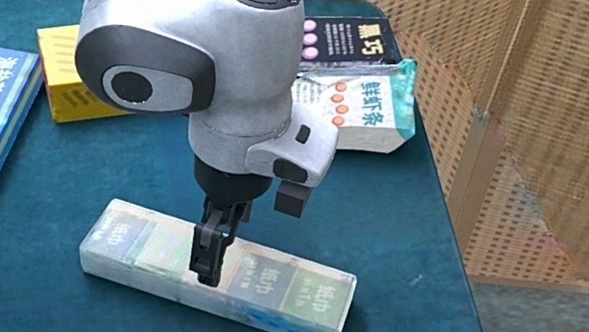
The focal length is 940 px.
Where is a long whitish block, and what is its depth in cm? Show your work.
Pixel: (315, 304)
Endpoints: (89, 231), (346, 314)
Size in pixels = sqrt((346 - 89)^2 + (314 - 231)^2) = 270 px
Real size ≈ 28.3 cm
Distance = focal length * real size / size in pixels = 940 * 28.3 / 270 = 98.5 cm
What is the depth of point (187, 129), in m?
1.162
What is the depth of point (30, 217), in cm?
104.9
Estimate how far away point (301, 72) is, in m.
1.179
